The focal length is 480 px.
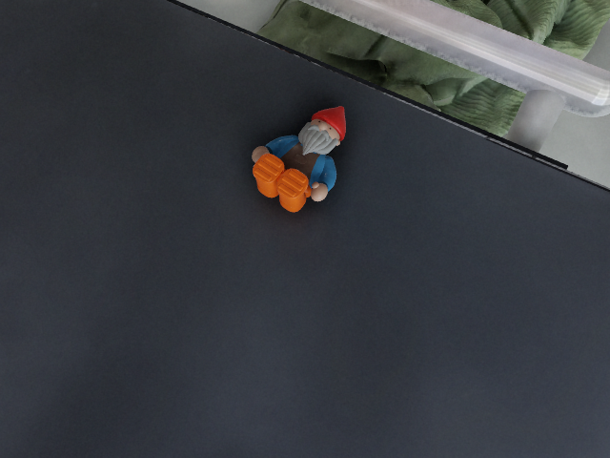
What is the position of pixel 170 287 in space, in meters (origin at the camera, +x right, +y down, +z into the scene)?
(-0.039, 0.017, 0.137)

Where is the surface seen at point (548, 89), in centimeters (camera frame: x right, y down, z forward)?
(8.0, -4.6, 15.6)

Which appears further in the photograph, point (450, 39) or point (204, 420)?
point (450, 39)

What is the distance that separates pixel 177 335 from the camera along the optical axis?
0.133m

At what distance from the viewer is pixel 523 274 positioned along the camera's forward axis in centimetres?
13.7

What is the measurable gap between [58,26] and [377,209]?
126 mm

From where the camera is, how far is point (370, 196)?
144 mm

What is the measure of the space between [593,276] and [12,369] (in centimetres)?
16.6

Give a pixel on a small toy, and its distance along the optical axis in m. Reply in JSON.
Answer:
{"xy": [274, 169], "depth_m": 0.131}

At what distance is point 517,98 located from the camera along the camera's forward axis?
37.0 centimetres

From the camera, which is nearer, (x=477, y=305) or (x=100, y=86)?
(x=477, y=305)

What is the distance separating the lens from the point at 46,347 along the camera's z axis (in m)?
0.133

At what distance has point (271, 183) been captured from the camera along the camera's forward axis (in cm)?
13.1

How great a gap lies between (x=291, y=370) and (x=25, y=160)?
105mm

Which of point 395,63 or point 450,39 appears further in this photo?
point 395,63

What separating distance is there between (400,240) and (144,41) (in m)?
0.109

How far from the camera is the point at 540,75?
0.504 ft

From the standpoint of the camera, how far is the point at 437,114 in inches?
6.03
